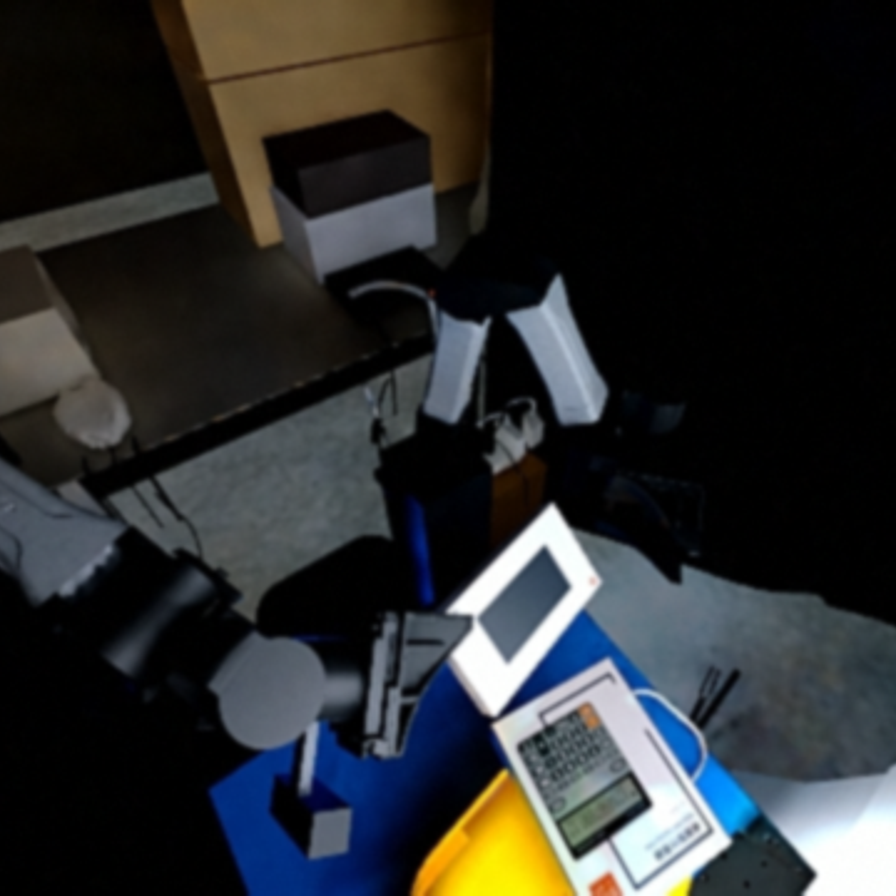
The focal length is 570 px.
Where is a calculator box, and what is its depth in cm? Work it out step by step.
Location: (606, 800)
Endpoints: (537, 832), (674, 753)
Size in the image = sqrt((674 - 537)^2 + (832 - 753)^2) = 158 px
Physical size: about 13.9 cm
Distance = focal length * physical size / size in the image = 570 * 13.9 / 158 = 50.1 cm
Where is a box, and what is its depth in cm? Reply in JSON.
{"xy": [521, 586], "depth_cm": 52.3}
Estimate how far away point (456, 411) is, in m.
0.801
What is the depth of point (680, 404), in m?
0.660
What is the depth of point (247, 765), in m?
0.652
